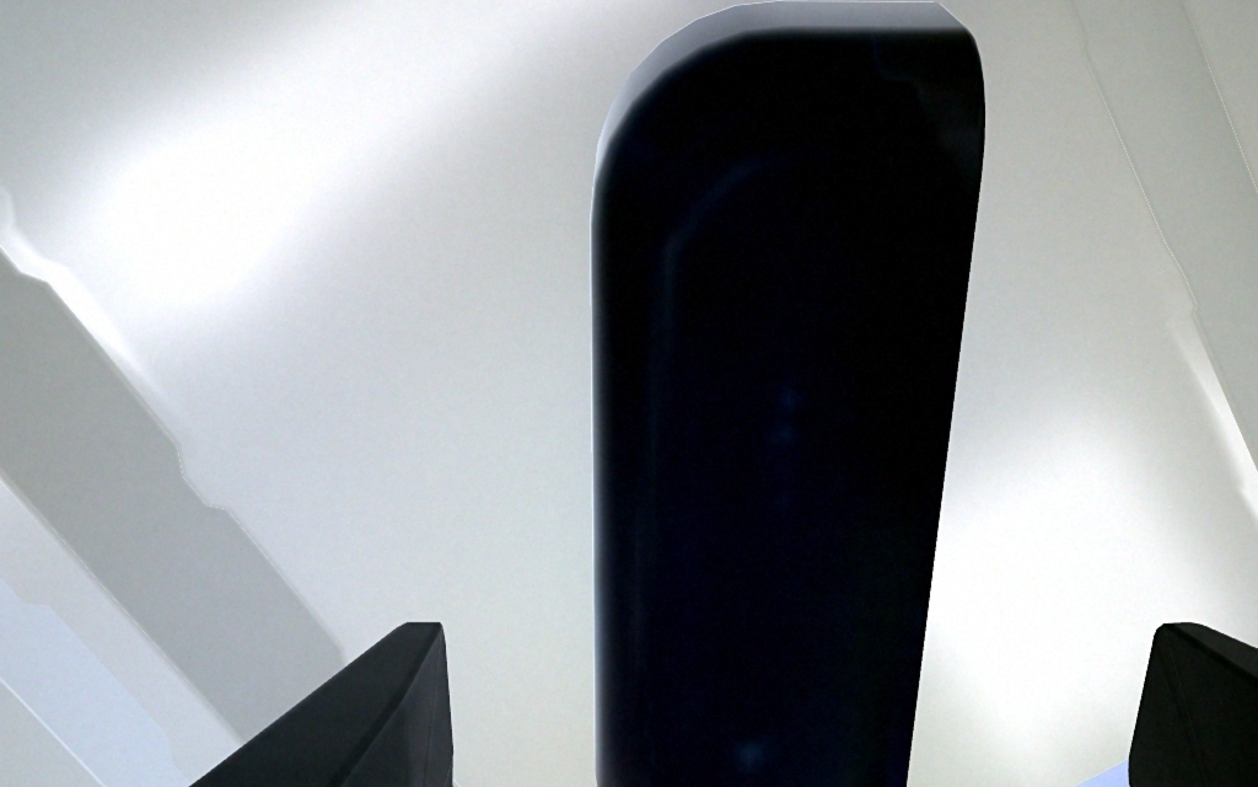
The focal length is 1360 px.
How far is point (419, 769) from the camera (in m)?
0.084
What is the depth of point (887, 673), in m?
0.123
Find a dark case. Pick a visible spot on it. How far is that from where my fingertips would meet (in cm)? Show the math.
Where the fingertips would meet: pixel (793, 694), depth ≈ 9.9 cm
Dark case: pixel (763, 309), depth ≈ 10.7 cm
Ahead = object depth - fingertip depth = 10.7 - 9.9 = 0.8 cm
Right of the fingertips ≈ -0.1 cm
Down from the fingertips ≈ -2.8 cm
Straight-line distance = √(ahead² + right² + down²) = √(0.8² + (-0.1)² + (-2.8)²) = 2.9 cm
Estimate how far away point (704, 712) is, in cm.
12.5
